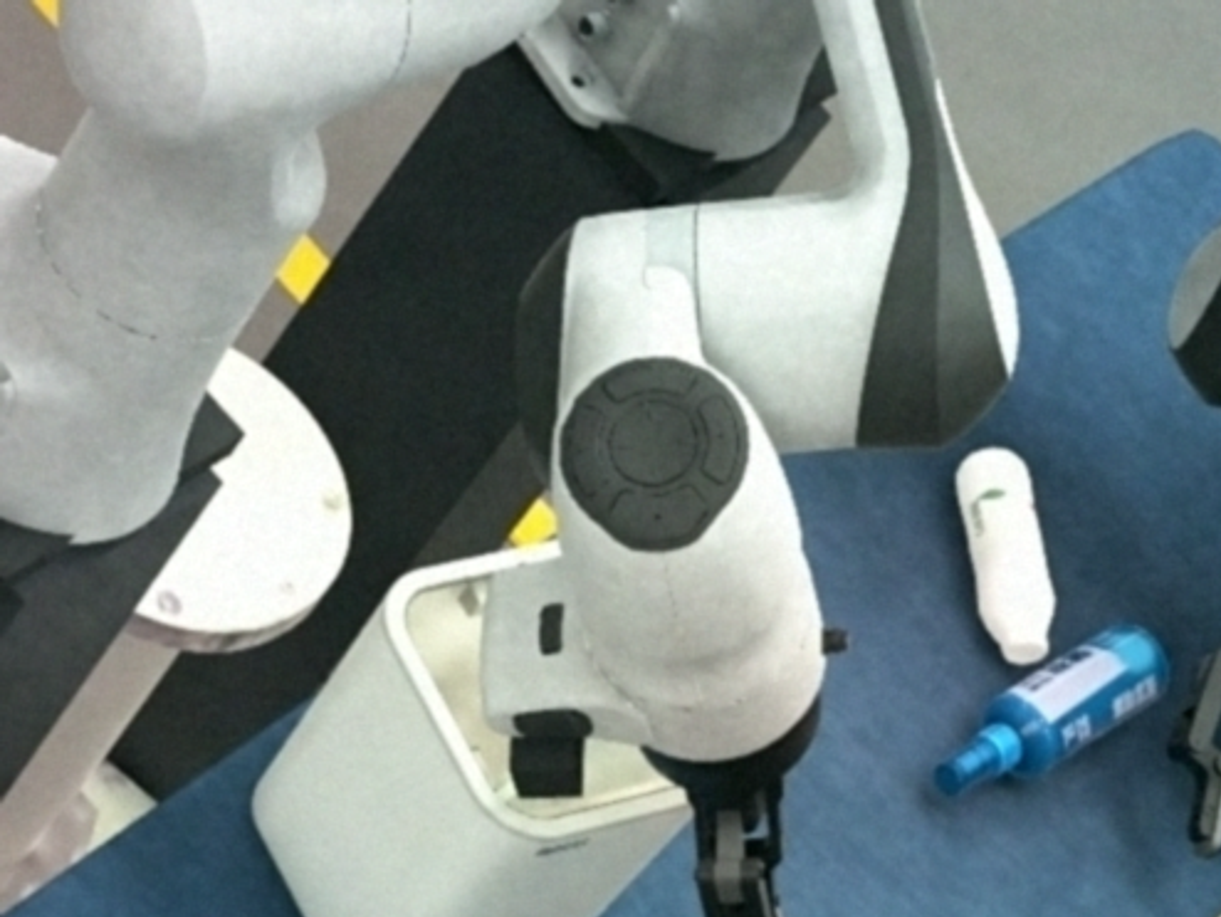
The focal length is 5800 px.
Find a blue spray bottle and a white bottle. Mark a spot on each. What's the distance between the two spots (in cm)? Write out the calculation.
Blue spray bottle: pixel (1061, 693), depth ≈ 291.5 cm
White bottle: pixel (1019, 626), depth ≈ 295.3 cm
Difference in the image plane ≈ 4.0 cm
Depth difference = 295.3 - 291.5 = 3.8 cm
Distance = √(difference in the image plane² + depth difference²) = √(4.0² + 3.8²) = 5.5 cm
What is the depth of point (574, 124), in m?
3.032
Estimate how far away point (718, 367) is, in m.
2.137
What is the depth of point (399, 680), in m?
2.558
